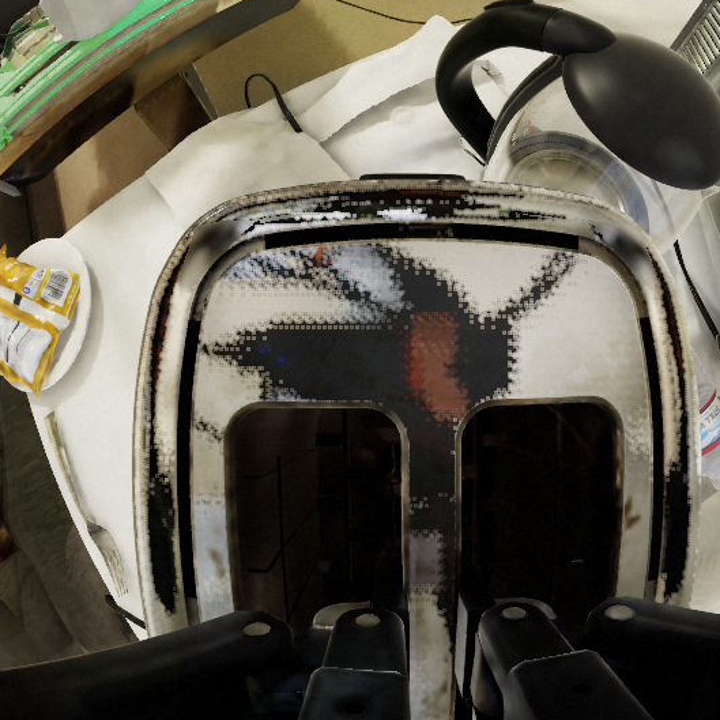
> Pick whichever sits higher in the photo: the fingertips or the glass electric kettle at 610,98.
the glass electric kettle at 610,98
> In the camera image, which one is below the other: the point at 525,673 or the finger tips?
the point at 525,673
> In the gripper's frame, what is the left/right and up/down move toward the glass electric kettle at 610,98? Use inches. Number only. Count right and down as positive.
(4, -8)
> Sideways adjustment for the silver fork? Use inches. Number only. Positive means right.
-12
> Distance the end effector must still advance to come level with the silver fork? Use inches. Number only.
10
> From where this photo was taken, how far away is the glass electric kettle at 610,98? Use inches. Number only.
7
